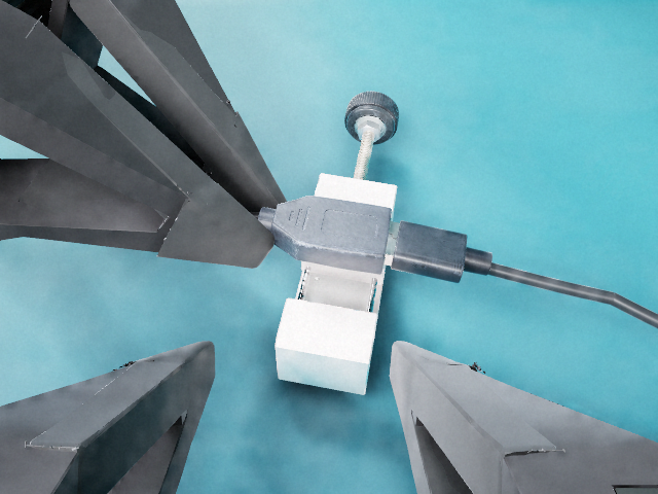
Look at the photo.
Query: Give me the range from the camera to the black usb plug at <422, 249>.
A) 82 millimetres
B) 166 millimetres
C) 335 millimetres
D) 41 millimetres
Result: B
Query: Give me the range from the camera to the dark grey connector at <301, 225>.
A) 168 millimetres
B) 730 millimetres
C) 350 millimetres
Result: A
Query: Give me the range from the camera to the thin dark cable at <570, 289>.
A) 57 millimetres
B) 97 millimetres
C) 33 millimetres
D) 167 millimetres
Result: D
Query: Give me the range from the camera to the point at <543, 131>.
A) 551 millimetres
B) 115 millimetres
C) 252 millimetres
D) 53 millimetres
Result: C
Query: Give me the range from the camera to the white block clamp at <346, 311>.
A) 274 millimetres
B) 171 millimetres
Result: B
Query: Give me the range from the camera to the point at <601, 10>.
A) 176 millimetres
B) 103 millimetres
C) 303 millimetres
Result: C
